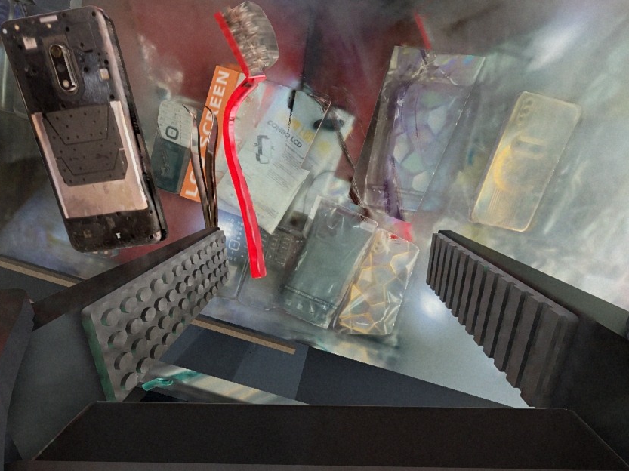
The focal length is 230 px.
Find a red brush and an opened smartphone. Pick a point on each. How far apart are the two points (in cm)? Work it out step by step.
Red brush: pixel (251, 32), depth ≈ 14.5 cm
Opened smartphone: pixel (81, 91), depth ≈ 15.4 cm
Difference across the image ≈ 12.0 cm
Depth difference = 15.4 - 14.5 = 0.9 cm
Total distance = sqrt(difference across the image^2 + depth difference^2) = sqrt(12.0^2 + 0.9^2) = 12.0 cm
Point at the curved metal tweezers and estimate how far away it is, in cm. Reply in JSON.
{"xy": [211, 203], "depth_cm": 16.8}
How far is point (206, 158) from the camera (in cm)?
16.2
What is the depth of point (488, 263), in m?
0.06
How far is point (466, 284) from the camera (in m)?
0.07
